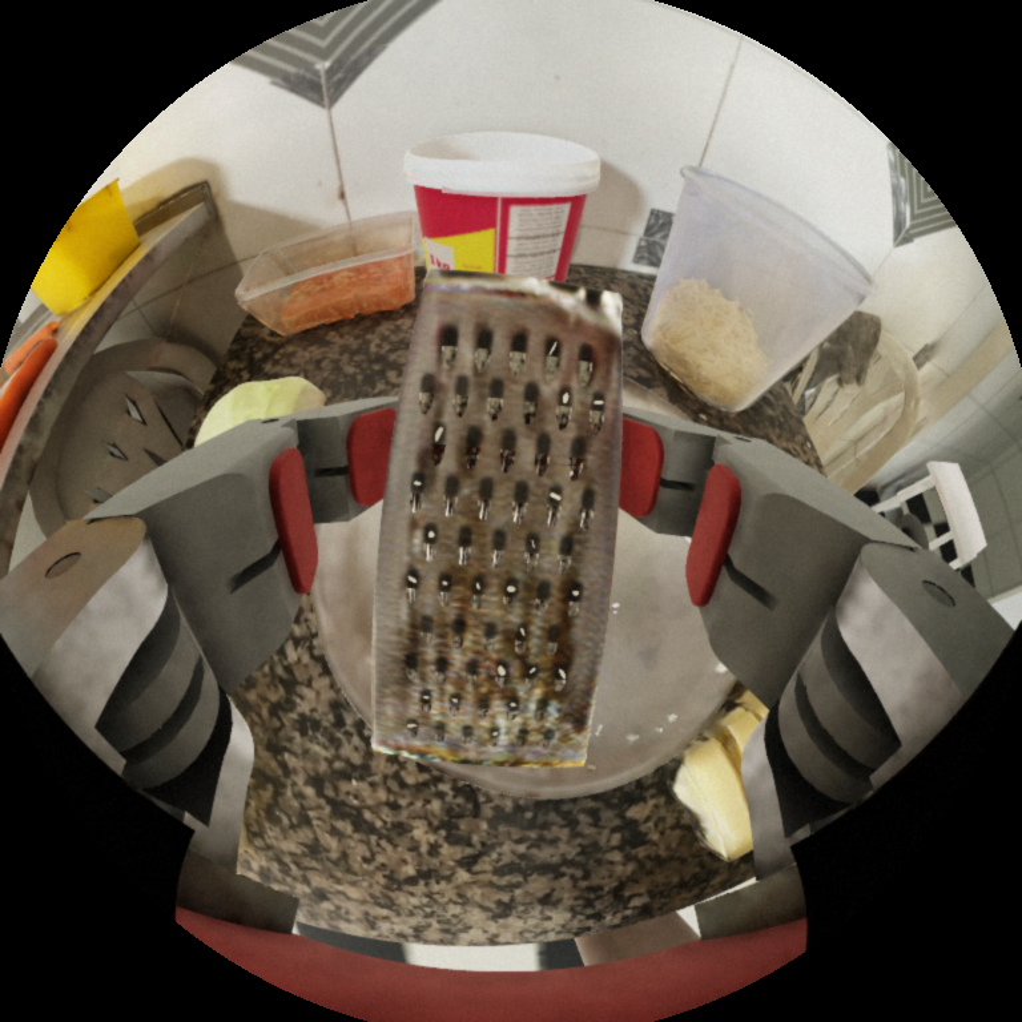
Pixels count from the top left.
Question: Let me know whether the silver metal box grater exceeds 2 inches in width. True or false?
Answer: True

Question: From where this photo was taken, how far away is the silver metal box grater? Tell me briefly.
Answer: Close to 4.2 inches.

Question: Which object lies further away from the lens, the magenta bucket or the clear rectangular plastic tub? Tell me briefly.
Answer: The clear rectangular plastic tub, by depth.

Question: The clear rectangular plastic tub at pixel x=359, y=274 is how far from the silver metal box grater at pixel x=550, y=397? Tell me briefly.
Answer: About 13.0 inches, straight-line.

